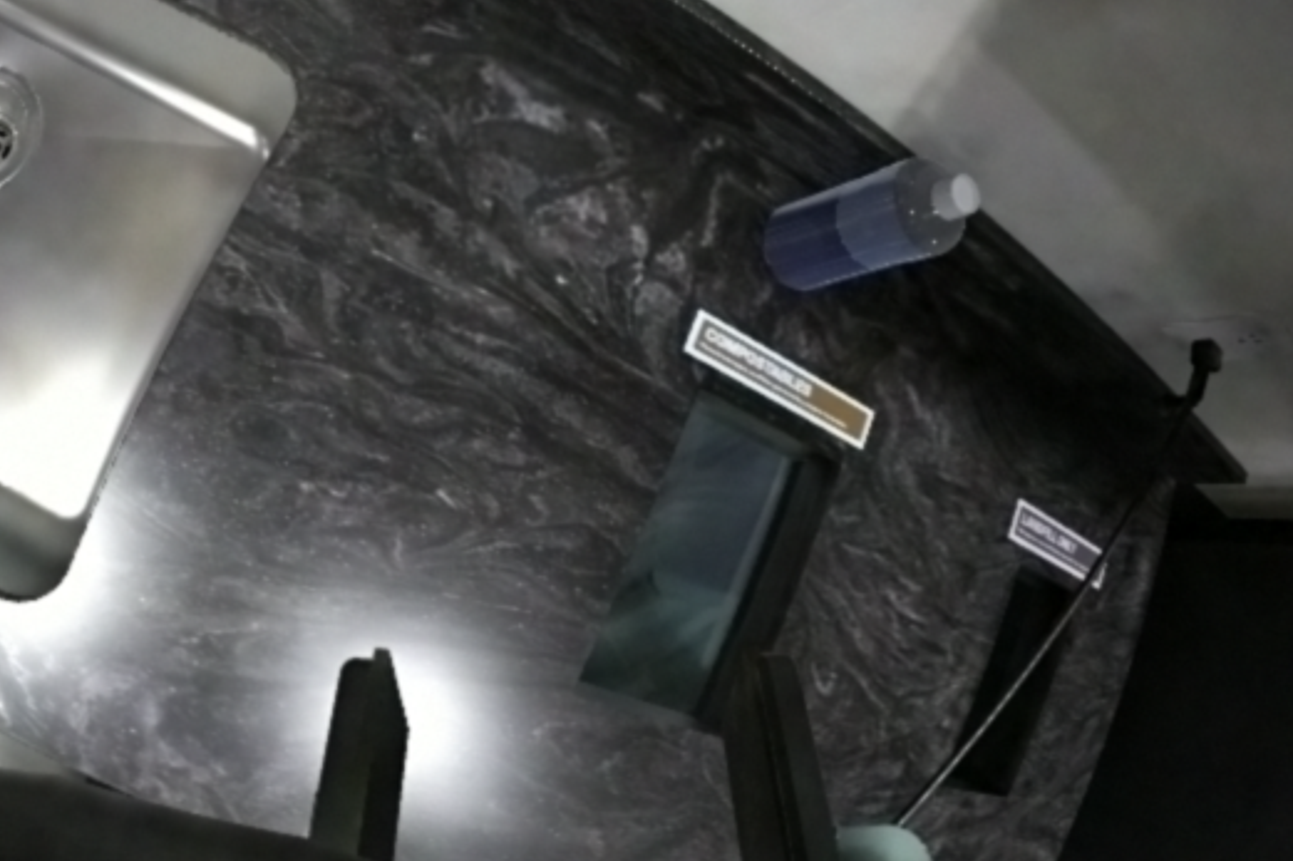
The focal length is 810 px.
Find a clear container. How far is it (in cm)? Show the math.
Position in the image: (864, 236)
Opposite edges: (847, 183), (876, 270)
Span in pixels = √((876 - 847)² + (270 - 183)²) = 92 px
True span ≈ 6.1 cm
Depth = focal length · true span / span in pixels = 810 · 6.1 / 92 = 53.7 cm
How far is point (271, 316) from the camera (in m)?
0.476
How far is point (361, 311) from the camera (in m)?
0.495
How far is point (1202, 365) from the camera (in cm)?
52.7
